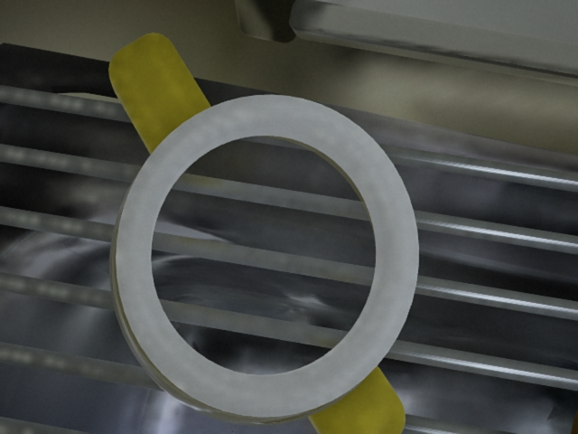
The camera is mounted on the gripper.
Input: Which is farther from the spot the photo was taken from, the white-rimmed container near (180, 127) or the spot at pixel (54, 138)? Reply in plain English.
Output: The spot at pixel (54, 138) is farther.
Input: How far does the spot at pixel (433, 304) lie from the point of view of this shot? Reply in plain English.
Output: 236 mm.
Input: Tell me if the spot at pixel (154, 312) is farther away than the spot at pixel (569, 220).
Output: No
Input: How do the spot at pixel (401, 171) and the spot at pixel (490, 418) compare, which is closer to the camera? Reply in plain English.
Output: The spot at pixel (401, 171) is closer.
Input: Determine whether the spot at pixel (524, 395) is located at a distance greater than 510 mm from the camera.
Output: No
